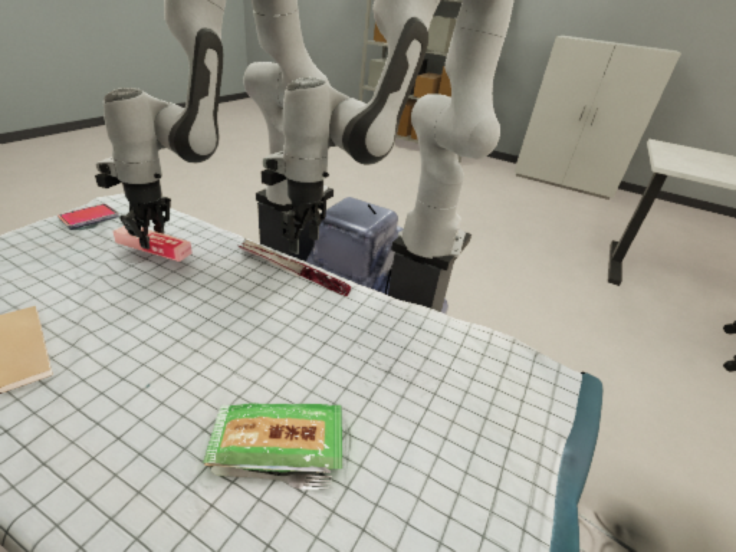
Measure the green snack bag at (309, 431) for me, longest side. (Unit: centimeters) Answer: 19.6 centimeters
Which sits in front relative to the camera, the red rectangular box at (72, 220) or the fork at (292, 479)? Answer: the fork
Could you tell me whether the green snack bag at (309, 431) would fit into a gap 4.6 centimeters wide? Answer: no
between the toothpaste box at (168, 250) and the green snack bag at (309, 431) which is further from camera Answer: the toothpaste box
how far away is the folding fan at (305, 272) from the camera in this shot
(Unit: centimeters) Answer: 100.2 centimeters
